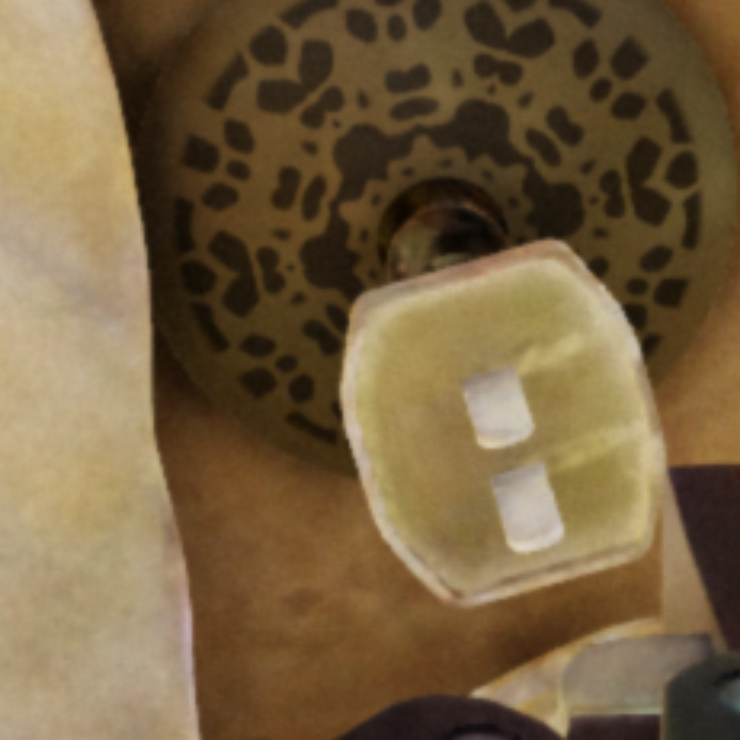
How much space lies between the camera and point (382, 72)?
0.283 metres

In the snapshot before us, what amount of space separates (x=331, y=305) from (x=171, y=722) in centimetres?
6.6

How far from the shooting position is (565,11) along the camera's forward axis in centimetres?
28.4

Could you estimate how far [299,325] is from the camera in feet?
0.974

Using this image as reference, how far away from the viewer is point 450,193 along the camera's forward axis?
0.284 meters

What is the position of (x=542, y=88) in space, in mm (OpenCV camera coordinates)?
(26, -42, 285)

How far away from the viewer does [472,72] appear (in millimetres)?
283

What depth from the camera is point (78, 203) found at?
0.285 metres

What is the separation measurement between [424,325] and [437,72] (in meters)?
0.077

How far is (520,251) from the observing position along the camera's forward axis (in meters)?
0.213

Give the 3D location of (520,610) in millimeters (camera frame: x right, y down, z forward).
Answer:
(26, 41, 332)

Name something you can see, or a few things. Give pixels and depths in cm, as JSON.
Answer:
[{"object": "pale yellow octagonal plug", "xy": [453, 398], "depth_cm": 22.0}]

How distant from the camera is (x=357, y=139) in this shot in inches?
11.21
